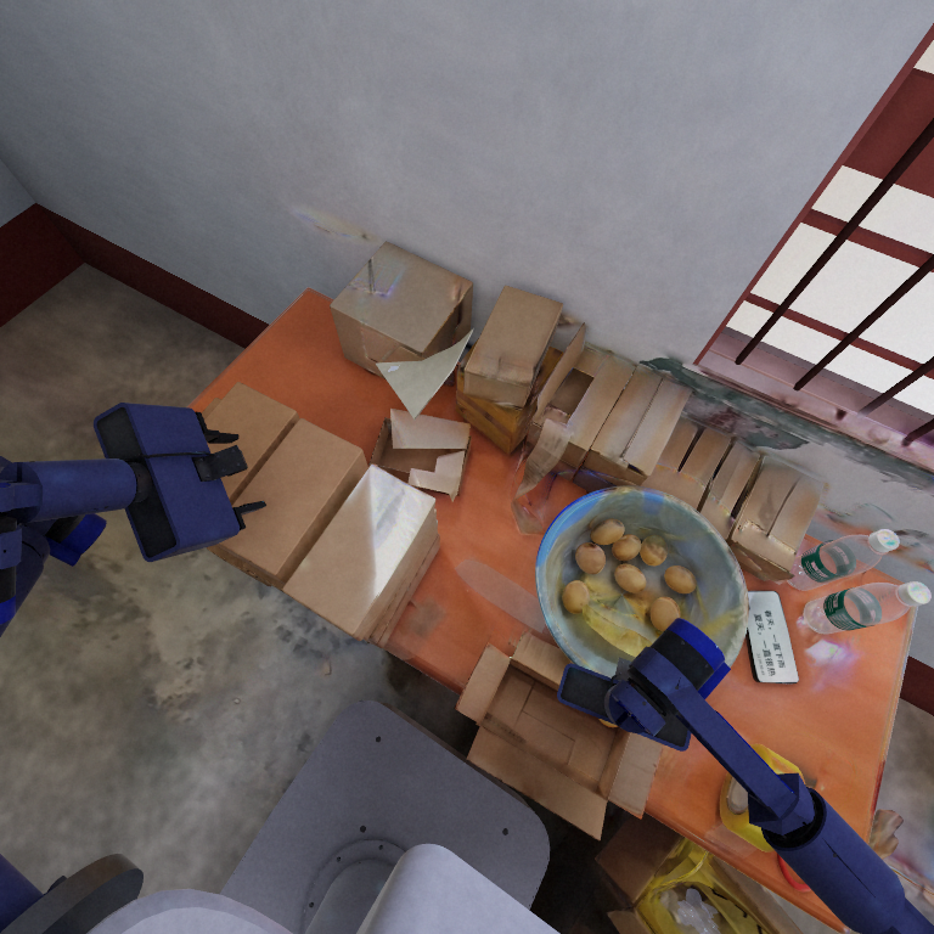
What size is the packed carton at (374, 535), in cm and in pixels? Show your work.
Actual size ≈ 20.4 cm
Edges: (321, 616), (409, 484)
Apparent size = √((409 − 321)² + (616 − 484)²) = 159 px
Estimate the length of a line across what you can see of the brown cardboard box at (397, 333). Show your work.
Actual size ≈ 26.7 cm
Edges: (366, 369), (451, 272)
Apparent size = √((451 − 366)² + (369 − 272)²) = 129 px
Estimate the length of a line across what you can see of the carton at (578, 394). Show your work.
Actual size ≈ 13.1 cm
Edges: (548, 377), (609, 412)
Apparent size = √((609 − 548)² + (412 − 377)²) = 70 px
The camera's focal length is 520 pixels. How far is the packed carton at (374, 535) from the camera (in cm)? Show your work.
Depth = focal length × actual size / apparent size = 520 × 20.4 / 159 = 66.7 cm
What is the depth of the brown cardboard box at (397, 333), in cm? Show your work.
Depth = focal length × actual size / apparent size = 520 × 26.7 / 129 = 107.6 cm
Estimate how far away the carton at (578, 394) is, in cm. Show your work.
Depth = focal length × actual size / apparent size = 520 × 13.1 / 70 = 97.3 cm
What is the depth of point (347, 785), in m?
1.138
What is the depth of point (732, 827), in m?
0.751
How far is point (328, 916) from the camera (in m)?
0.815
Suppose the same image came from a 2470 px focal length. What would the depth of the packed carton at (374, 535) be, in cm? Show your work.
Depth = focal length × actual size / apparent size = 2470 × 20.4 / 159 = 316.9 cm
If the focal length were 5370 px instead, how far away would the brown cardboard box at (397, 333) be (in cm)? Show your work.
Depth = focal length × actual size / apparent size = 5370 × 26.7 / 129 = 1111.5 cm
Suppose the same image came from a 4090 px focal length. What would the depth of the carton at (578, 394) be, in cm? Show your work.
Depth = focal length × actual size / apparent size = 4090 × 13.1 / 70 = 765.4 cm
